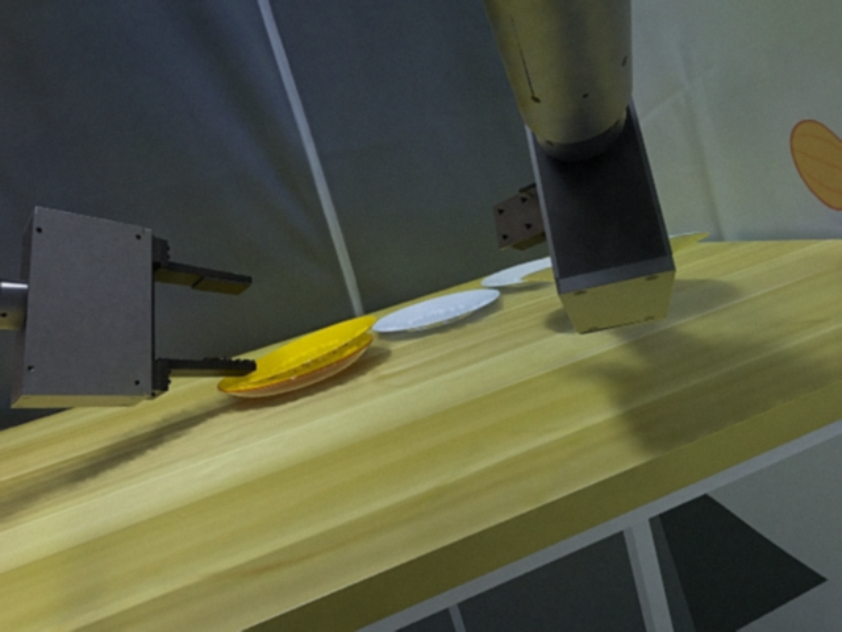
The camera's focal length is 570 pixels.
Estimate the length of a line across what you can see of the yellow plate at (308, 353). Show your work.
Physical size ≈ 13.6 cm
Opposite edges: (232, 385), (376, 321)
Apparent size = √((376 - 232)² + (385 - 321)²) = 158 px
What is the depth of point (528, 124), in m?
0.216
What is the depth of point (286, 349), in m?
0.582
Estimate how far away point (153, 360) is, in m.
0.451
